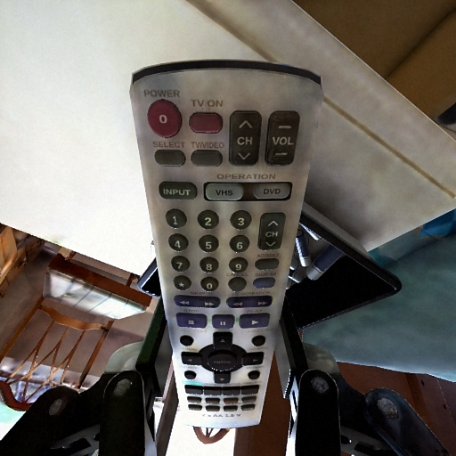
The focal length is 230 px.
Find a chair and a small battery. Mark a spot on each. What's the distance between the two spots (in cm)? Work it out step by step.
Chair: pixel (116, 297), depth ≈ 111.3 cm
Small battery: pixel (305, 255), depth ≈ 21.5 cm
Difference in the image plane ≈ 68.9 cm
Depth difference = 111.3 - 21.5 = 89.8 cm
Straight-line distance = sqrt(difference in the image plane^2 + depth difference^2) = sqrt(68.9^2 + 89.8^2) = 113.2 cm
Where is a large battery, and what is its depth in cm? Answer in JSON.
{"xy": [329, 257], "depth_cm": 20.9}
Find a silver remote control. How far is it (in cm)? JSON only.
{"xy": [234, 136], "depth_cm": 5.9}
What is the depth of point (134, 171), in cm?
20.2
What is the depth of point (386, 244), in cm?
25.1
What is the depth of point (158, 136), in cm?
6.2
